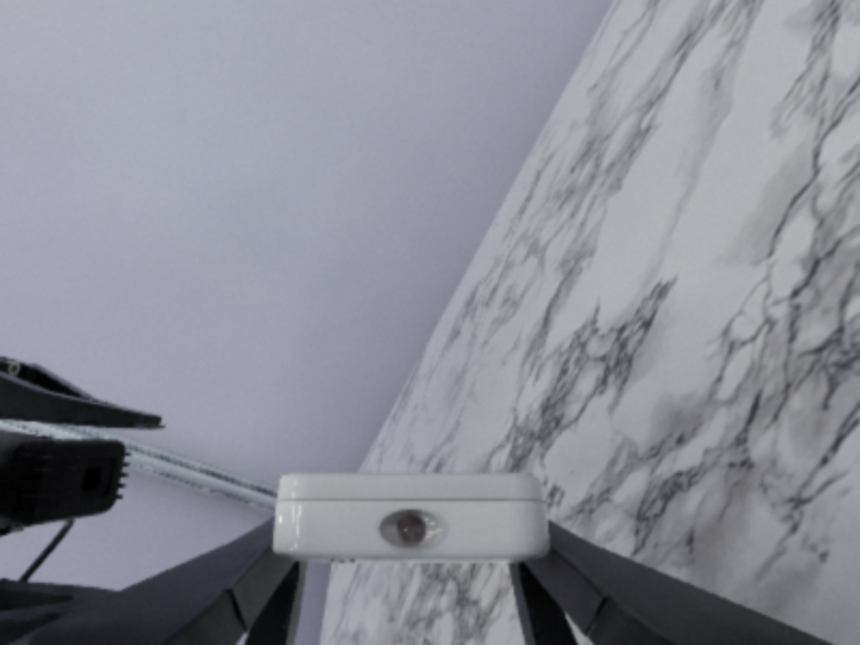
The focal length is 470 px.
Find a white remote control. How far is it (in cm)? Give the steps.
Location: (495, 532)
Edge pixels: (275, 518), (545, 518)
Size in pixels = 545 - 275 = 270 px
Actual size ≈ 5.2 cm
Depth = focal length · actual size / size in pixels = 470 · 5.2 / 270 = 9.1 cm
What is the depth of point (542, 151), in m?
0.484
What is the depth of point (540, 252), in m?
0.389
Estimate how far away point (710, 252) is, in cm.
21.4
